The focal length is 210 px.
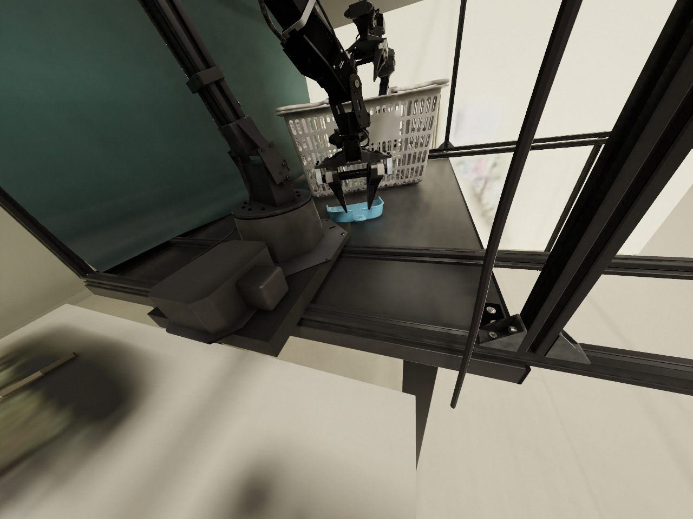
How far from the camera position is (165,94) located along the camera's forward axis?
1.709ft

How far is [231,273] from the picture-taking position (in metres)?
0.220

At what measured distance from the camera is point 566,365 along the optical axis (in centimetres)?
18.3

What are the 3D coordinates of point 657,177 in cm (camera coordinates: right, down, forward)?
(14.7, -3.9, 9.7)

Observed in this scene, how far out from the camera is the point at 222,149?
2.194ft

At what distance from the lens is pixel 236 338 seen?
21.4cm

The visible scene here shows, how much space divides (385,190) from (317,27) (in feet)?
1.478

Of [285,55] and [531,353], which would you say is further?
[285,55]

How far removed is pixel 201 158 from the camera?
0.608 m

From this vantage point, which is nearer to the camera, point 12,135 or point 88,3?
point 12,135

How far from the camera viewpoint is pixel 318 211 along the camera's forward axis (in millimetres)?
605

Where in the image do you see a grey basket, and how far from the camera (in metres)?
(386,129), 0.565 metres

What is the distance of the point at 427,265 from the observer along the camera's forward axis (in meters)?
0.331

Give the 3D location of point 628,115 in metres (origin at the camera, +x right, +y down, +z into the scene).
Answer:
(0.134, -0.068, 0.098)

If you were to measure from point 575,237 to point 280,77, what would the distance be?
1.199m

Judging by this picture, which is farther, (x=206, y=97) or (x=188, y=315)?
(x=206, y=97)

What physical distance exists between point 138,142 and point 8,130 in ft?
0.561

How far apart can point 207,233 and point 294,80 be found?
92.2cm
